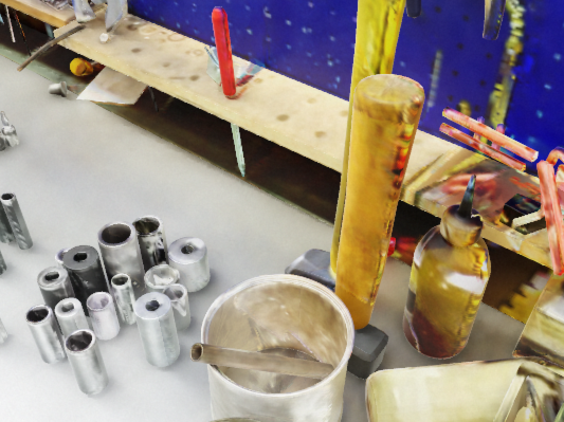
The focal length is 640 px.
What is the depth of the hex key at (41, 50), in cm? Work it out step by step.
Real span ≈ 8.4 cm
Opposite edges: (17, 68), (79, 25)
Span in the image = sqrt((79 - 17)^2 + (68 - 25)^2) = 75 px
Depth = focal length * real span / span in the image = 640 * 8.4 / 75 = 71.7 cm
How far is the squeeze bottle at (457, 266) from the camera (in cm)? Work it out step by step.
Real span ≈ 5.9 cm
Opposite edges: (412, 259), (490, 272)
Span in the image = sqrt((490 - 412)^2 + (272 - 259)^2) = 79 px
Depth = focal length * real span / span in the image = 640 * 5.9 / 79 = 47.8 cm
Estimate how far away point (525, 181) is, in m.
0.549
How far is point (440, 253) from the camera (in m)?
0.465
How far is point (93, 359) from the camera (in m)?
0.470
